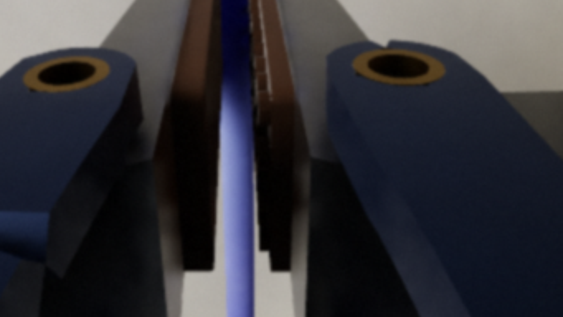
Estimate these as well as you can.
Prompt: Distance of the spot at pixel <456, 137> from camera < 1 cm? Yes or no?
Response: no

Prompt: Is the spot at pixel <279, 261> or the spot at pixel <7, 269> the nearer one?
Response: spot at pixel <7, 269>

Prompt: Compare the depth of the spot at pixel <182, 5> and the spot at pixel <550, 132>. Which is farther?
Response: spot at pixel <182, 5>

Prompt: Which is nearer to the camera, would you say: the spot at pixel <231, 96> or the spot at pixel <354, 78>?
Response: spot at pixel <354, 78>

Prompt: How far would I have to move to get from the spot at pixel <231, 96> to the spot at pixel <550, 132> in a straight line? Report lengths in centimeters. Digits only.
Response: 6.5

